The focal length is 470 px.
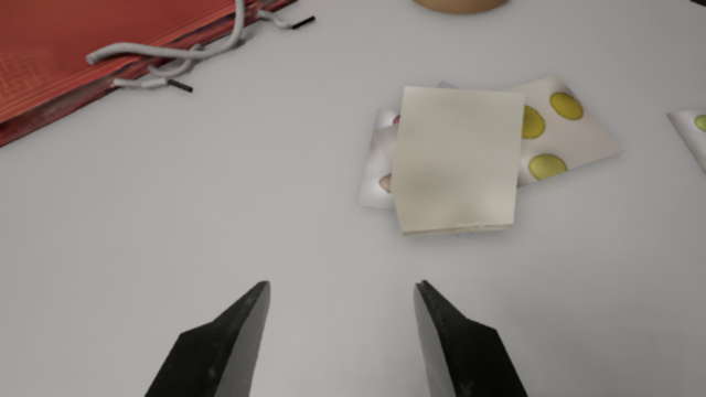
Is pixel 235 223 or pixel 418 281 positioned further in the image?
pixel 235 223

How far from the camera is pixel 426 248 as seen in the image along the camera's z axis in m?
0.260

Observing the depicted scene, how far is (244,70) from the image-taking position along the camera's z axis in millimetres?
348

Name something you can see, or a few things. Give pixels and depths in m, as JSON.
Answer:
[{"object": "sticker sheet", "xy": [376, 182], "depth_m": 0.281}, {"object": "flat cream rectangle", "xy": [448, 139], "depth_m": 0.284}]

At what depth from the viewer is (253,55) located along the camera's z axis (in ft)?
1.169

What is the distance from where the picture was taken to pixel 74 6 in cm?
37.7

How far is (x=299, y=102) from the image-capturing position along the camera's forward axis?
0.327m

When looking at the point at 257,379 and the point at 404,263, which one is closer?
the point at 257,379

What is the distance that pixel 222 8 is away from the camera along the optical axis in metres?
0.366

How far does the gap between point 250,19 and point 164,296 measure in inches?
9.14

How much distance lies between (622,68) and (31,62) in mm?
419

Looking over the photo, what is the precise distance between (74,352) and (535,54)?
1.130 ft

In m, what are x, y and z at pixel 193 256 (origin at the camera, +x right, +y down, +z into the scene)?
(-0.090, 0.033, 0.265)

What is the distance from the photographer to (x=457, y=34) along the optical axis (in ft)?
1.174

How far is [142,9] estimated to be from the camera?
14.61 inches

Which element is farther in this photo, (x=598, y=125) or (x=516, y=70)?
(x=516, y=70)

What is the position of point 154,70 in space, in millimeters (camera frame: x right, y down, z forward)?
(-145, -94, 345)

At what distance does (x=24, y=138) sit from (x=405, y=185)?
10.29 inches
